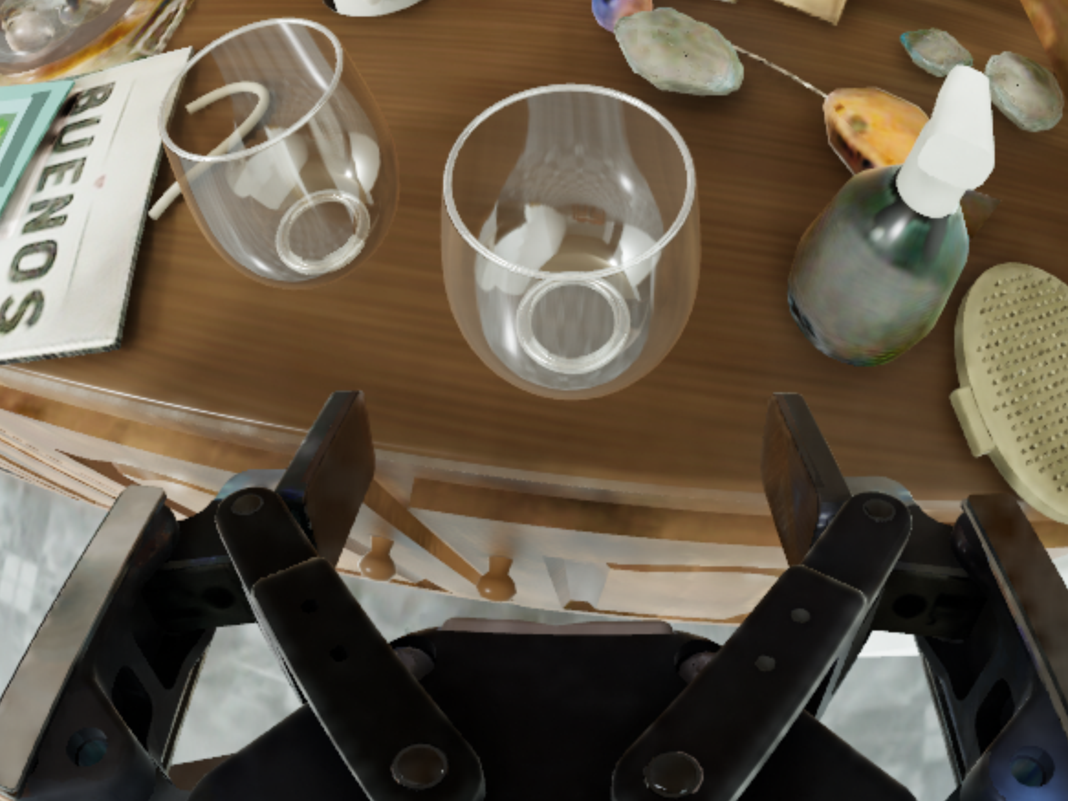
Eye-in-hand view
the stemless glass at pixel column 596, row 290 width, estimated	7.1 cm.
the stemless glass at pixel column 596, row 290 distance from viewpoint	17.4 cm.
